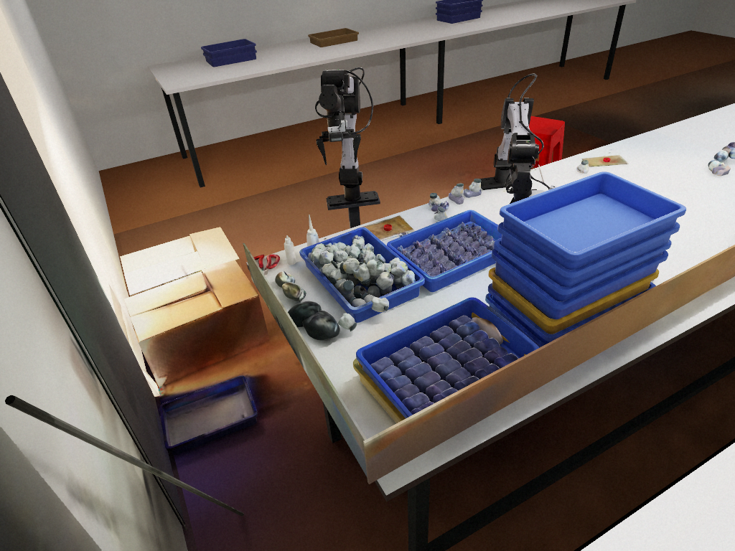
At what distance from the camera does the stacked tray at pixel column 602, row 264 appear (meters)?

1.13 m.

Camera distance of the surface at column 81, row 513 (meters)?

0.82 m.

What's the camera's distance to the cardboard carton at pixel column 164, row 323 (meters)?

2.22 m.

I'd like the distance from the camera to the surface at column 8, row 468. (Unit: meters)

0.62 m.

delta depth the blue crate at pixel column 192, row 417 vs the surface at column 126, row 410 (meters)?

0.68 m.

